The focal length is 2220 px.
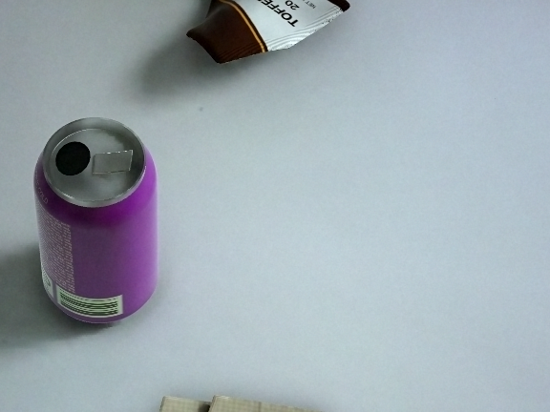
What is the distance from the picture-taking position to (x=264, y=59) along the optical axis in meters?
1.361

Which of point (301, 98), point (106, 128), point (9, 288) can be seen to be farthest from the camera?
point (301, 98)

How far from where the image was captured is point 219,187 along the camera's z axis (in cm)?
130.7

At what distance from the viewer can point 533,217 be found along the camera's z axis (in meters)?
1.303

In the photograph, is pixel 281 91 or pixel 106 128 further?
pixel 281 91

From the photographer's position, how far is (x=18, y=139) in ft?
4.334

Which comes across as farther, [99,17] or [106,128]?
[99,17]

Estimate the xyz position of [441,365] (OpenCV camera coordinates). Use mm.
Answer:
(94, 90, 1246)

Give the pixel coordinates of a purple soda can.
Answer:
[112, 279]

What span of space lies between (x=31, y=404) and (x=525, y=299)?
0.288 metres

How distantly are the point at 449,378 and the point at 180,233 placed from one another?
0.179m

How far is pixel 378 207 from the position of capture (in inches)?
51.32

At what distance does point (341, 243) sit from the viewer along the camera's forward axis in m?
1.289

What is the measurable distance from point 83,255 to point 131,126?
6.43 inches

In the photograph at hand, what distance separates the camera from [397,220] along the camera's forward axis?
4.261 feet

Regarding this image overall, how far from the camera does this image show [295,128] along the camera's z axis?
4.373 feet

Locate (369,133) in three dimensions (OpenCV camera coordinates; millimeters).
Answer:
(57, -44, 1333)

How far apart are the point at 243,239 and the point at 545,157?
0.628 ft
